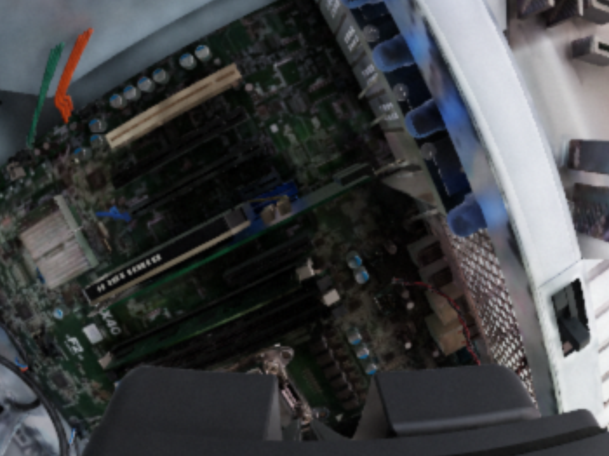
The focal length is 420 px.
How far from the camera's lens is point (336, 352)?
265mm

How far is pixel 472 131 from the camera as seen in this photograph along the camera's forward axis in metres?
0.09

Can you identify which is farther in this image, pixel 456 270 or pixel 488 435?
pixel 456 270

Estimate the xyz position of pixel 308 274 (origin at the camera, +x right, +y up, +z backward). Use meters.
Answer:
(0.002, -0.026, -0.234)

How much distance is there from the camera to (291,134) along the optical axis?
0.774 ft

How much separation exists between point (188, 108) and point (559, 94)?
0.26 m

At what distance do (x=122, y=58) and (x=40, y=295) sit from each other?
0.17 m

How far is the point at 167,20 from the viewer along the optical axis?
218 millimetres

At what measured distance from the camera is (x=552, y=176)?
93 mm

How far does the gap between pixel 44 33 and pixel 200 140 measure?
10.3cm

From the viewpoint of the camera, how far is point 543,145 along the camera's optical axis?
9.1 centimetres

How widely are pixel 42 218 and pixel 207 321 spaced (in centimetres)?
12.2

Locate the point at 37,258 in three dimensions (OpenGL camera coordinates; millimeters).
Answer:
(-171, -22, -230)

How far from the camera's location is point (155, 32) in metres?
0.23

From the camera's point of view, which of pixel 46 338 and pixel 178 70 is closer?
pixel 178 70

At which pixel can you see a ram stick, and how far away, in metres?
(225,310), 0.232 metres

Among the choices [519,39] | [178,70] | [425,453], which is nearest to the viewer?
[425,453]

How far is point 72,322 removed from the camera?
0.25m

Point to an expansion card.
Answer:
(183, 256)
